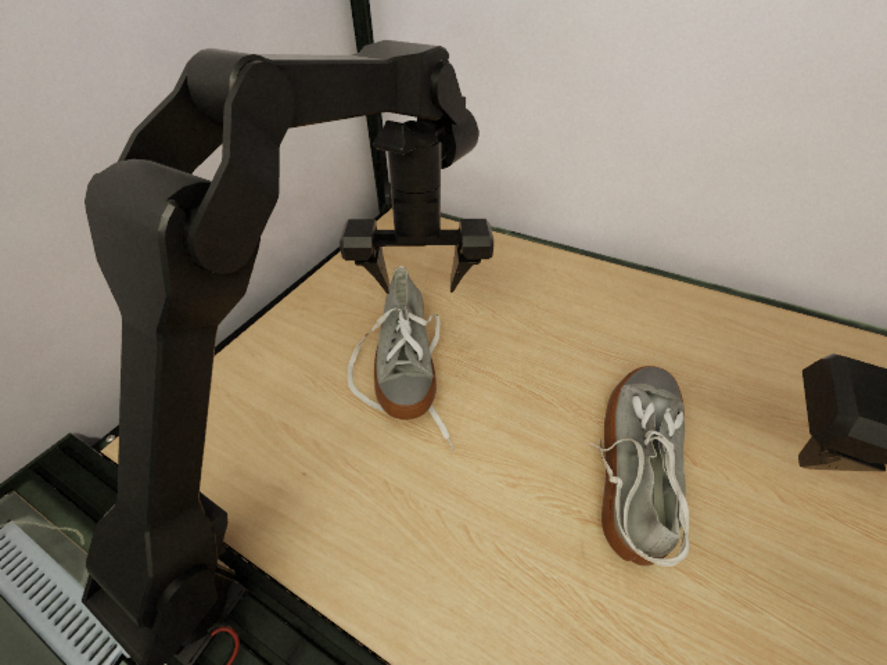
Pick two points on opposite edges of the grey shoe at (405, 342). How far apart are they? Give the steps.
True size ≈ 7.2 cm
Opposite edges: (378, 342), (428, 342)
Size in the image = 428 − 378 = 50 px
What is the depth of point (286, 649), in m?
0.335
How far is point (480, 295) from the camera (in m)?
0.671
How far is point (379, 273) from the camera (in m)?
0.472
